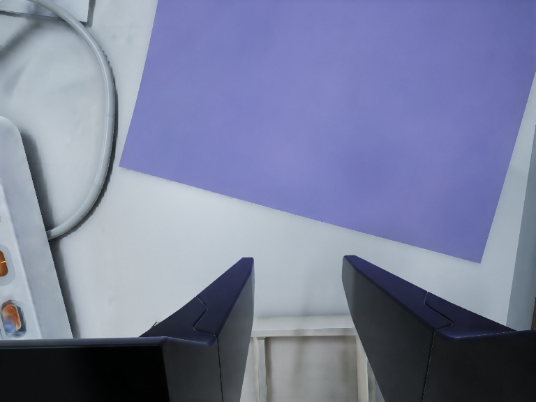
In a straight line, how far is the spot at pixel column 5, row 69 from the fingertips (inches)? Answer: 12.5 in
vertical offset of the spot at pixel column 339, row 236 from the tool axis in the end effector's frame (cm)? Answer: 5.0 cm down
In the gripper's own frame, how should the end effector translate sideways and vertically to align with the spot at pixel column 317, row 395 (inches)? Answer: 1.3 in to the right / 7.1 in down
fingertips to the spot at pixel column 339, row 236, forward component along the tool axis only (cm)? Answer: 14.3 cm
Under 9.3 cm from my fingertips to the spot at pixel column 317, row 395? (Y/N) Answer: N
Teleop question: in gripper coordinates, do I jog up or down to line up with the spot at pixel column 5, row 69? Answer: up
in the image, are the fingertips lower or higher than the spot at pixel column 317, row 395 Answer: higher
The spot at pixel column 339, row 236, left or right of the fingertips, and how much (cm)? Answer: 5.2 cm to the right
